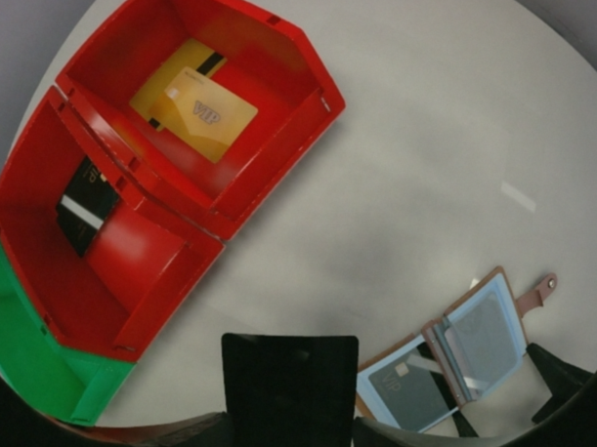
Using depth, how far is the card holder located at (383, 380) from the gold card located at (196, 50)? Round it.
32 centimeters.
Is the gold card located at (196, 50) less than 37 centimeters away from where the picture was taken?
Yes.
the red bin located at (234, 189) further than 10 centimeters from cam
Yes.
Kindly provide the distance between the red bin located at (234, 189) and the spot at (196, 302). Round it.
10 centimeters.
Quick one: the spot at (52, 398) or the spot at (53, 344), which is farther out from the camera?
The spot at (52, 398).
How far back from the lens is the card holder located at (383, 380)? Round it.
19 centimeters.
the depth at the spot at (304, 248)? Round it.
20 centimeters.
